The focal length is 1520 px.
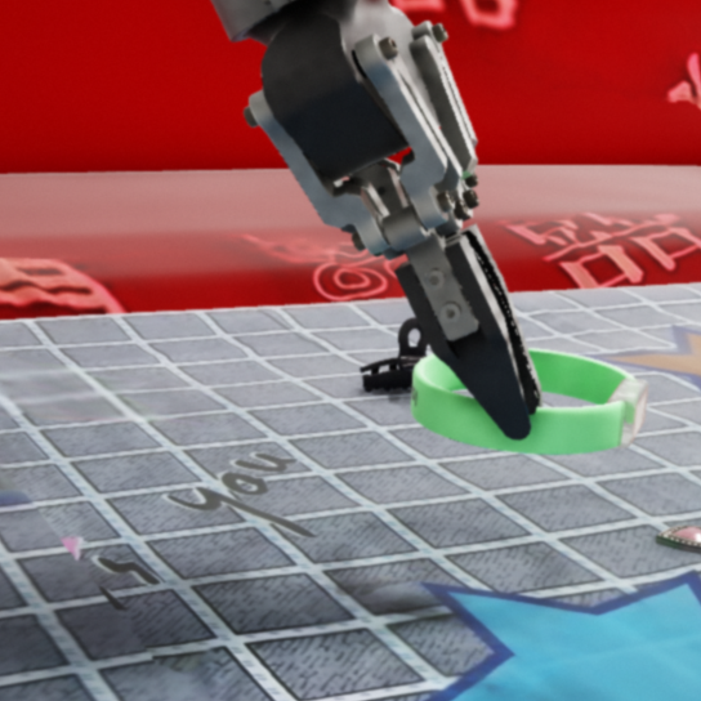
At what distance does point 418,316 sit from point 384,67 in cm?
7.4

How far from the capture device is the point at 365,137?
15.36 inches

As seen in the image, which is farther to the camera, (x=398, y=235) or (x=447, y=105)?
(x=447, y=105)

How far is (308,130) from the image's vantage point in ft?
1.267

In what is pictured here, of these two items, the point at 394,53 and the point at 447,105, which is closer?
the point at 394,53

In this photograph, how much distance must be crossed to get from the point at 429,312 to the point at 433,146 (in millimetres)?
50

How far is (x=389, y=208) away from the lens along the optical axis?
1.437 feet

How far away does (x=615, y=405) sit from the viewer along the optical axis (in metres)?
0.442

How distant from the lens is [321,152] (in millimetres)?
393

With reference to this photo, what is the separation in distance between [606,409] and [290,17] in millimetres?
144

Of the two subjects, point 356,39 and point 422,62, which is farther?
point 422,62

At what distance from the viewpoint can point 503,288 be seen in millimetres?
429

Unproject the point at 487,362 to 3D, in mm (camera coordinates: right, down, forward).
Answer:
(38, 3, 423)

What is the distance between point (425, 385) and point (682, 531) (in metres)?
0.110

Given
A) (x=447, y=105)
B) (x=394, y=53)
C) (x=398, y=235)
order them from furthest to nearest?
1. (x=447, y=105)
2. (x=398, y=235)
3. (x=394, y=53)

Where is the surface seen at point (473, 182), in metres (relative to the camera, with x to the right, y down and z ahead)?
(0.036, -0.049, 0.441)

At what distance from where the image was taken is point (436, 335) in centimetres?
41.9

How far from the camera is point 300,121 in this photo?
0.383 metres

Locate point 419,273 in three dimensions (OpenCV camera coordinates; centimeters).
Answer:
(1.9, -2.1, 41.5)

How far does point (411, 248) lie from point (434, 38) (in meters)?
0.075

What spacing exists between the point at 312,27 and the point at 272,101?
22mm

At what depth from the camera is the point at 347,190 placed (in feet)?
1.311

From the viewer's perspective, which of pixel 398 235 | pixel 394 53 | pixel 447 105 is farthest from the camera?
pixel 447 105
